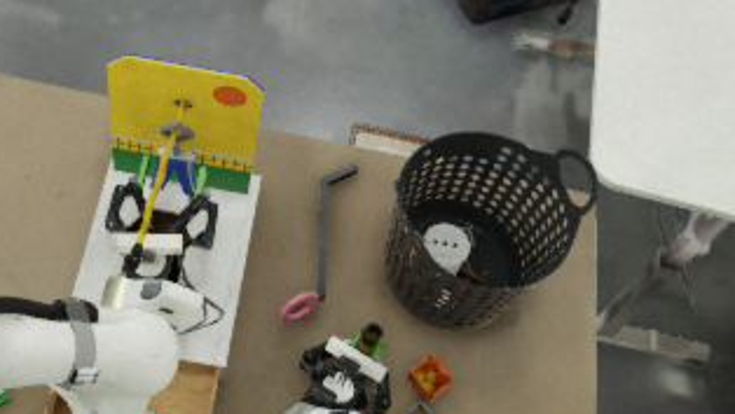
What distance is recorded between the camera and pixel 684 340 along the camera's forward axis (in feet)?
8.47

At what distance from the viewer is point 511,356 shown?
60.61 inches

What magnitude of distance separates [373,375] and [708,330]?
1.58 meters

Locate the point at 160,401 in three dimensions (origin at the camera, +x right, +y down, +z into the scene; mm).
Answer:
(-283, 260, 1407)

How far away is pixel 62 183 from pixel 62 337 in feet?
1.85

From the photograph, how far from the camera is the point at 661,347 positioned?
8.411 ft

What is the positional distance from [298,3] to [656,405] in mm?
1416

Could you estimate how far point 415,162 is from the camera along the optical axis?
1467mm

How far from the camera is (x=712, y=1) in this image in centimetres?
194.7

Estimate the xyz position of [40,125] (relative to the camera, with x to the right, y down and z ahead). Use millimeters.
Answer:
(-517, -129, 1580)

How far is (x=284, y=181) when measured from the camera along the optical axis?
1.61 m

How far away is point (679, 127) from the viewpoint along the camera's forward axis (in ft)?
5.88

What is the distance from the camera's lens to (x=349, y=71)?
2835 mm
